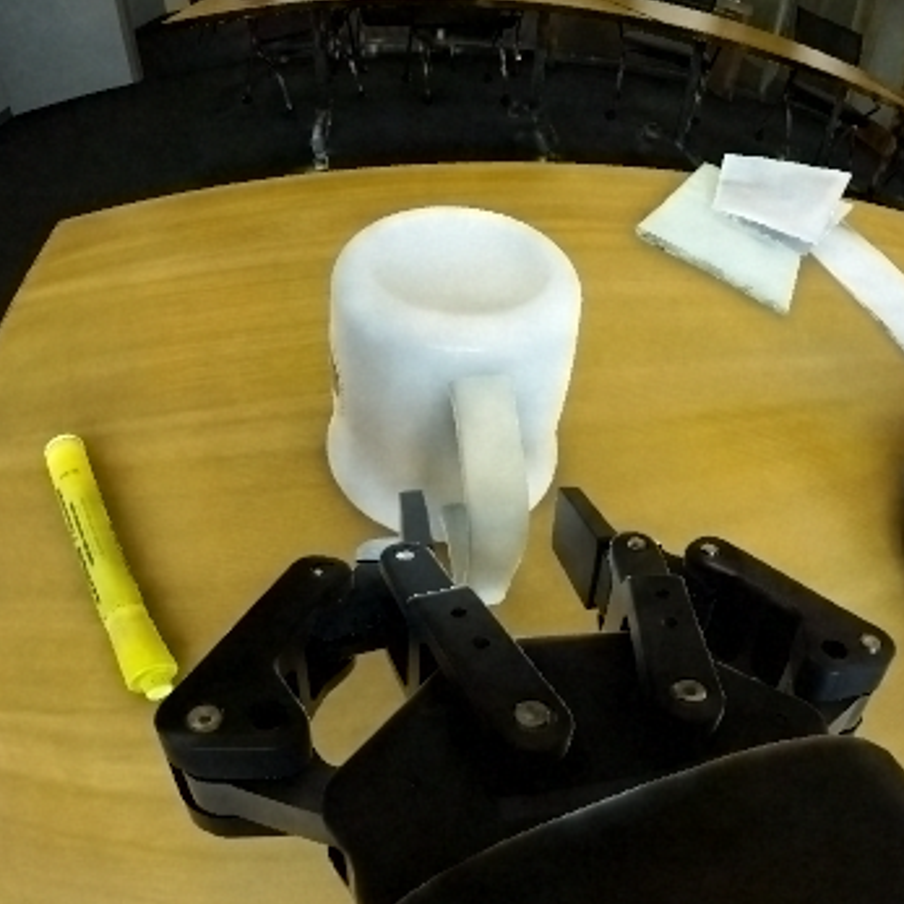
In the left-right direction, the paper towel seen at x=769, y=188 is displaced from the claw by 28.1 cm right.
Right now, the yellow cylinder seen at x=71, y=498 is 15.7 cm from the gripper tips.
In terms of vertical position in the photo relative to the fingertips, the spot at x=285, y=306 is further up.
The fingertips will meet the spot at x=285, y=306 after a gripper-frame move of 8.3 cm left, 5.6 cm up and 14.2 cm forward.
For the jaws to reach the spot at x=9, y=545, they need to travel 19.5 cm left, 2.9 cm down and 2.4 cm forward.
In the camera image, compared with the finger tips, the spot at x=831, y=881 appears lower.
